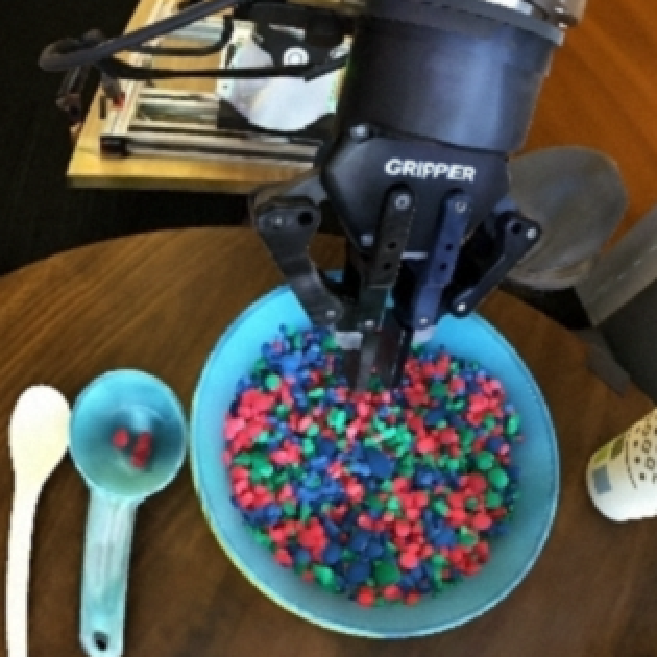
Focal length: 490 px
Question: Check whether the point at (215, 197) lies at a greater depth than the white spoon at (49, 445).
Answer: Yes

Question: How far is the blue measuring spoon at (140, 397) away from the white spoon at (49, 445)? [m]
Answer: 0.060 m

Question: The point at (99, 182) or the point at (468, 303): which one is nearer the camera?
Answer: The point at (468, 303)

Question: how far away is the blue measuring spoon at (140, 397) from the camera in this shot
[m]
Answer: 0.251 m

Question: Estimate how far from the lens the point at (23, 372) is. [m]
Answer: 0.250 m

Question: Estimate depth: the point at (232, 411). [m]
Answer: 0.225 m

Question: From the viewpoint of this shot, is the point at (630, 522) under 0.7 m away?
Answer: Yes

